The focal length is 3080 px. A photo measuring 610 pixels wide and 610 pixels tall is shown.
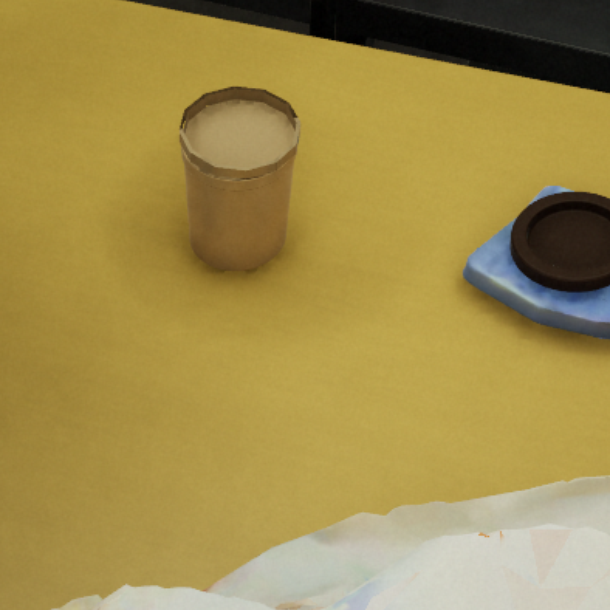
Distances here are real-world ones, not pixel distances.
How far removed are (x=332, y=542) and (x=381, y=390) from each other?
138mm

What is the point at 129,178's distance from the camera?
1.142 m

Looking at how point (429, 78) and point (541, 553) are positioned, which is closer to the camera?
point (541, 553)

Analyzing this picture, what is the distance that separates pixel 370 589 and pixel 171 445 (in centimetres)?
34.7

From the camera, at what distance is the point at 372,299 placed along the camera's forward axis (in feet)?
3.608

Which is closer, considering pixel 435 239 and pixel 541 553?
pixel 541 553

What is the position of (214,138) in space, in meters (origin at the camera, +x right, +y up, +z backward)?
(-0.032, 0.058, -1.083)

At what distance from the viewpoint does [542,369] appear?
1077 millimetres

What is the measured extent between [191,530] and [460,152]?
209 millimetres

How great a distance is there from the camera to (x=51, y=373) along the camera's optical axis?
1073mm

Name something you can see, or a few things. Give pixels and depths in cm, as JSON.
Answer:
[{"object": "light brown container", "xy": [251, 203], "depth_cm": 108.0}]

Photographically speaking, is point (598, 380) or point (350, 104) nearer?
point (598, 380)

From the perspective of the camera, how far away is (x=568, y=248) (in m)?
1.097

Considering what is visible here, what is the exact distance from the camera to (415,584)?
27.80 inches

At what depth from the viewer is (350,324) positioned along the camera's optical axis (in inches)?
42.96

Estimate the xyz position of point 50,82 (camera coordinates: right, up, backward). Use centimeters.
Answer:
(-9.7, 8.5, -117.9)

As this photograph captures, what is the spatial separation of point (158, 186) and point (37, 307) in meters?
0.075

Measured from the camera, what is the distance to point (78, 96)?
1.173 m
